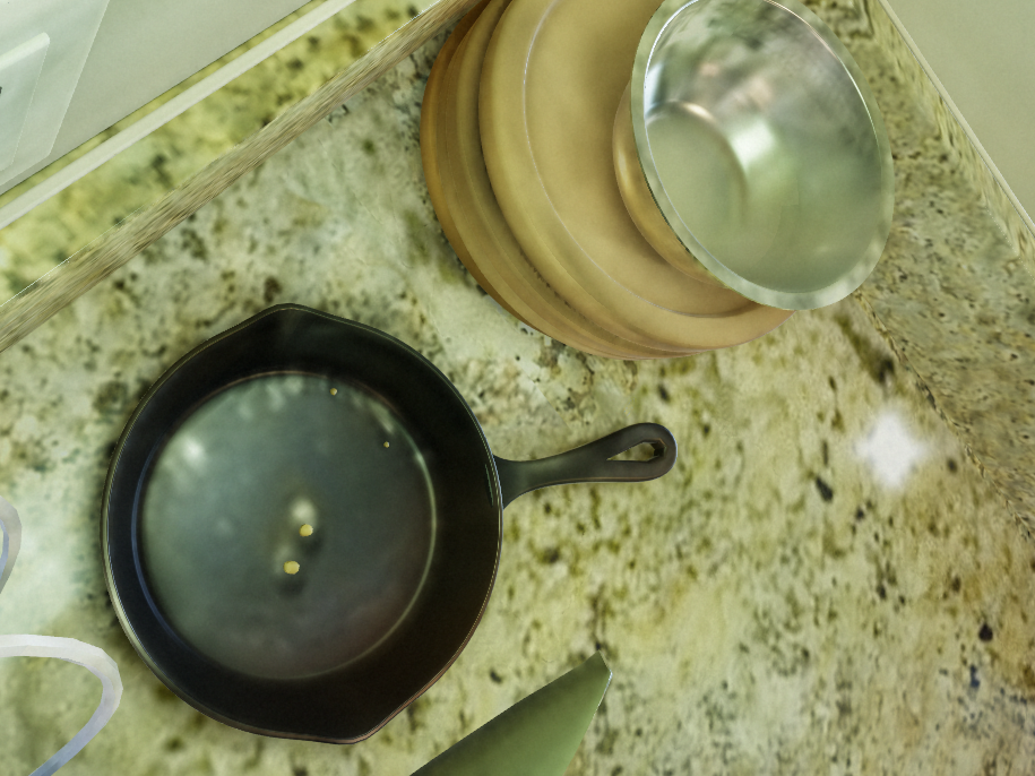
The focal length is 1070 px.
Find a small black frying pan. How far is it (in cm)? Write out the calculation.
Location: (380, 511)
Endpoints: (214, 335), (478, 626)
Size in pixels = √((478 − 214)² + (626 − 335)²) = 393 px
True size ≈ 15.5 cm
Depth = focal length × true size / size in pixels = 1070 × 15.5 / 393 = 42.2 cm
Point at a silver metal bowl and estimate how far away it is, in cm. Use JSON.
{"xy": [787, 164], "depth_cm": 48.4}
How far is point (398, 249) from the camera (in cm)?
48.0
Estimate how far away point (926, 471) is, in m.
0.625
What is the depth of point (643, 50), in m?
0.400
